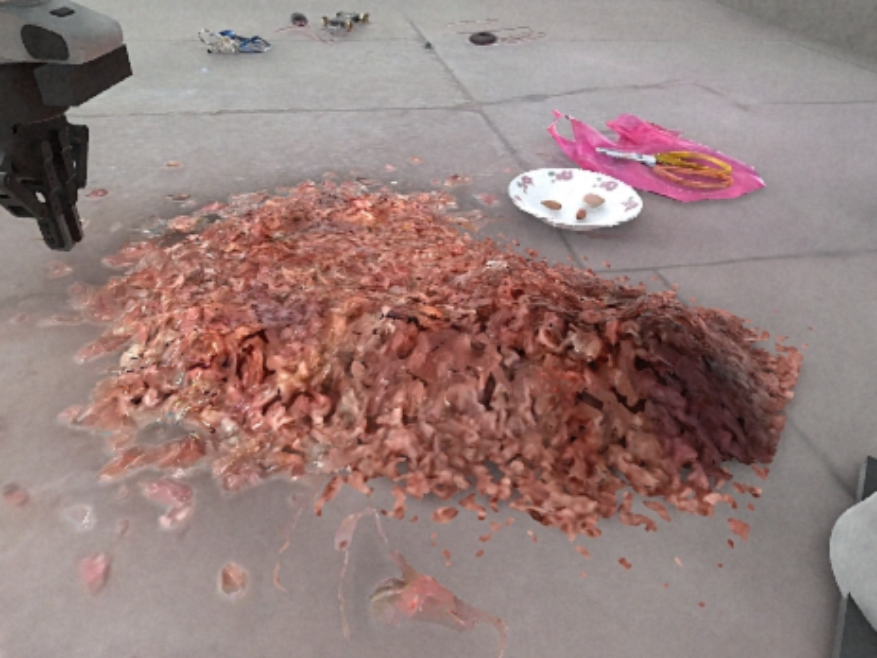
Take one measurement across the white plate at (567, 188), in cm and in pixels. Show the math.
True size ≈ 15.2 cm
Opposite edges: (512, 199), (640, 199)
Size in pixels = 640 - 512 = 128 px
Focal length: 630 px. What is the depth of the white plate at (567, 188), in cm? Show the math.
Depth = focal length * true size / size in pixels = 630 * 15.2 / 128 = 74.8 cm
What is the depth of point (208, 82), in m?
1.116
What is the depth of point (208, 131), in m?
0.919
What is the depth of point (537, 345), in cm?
47.0
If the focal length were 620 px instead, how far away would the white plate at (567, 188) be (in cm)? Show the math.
Depth = focal length * true size / size in pixels = 620 * 15.2 / 128 = 73.6 cm
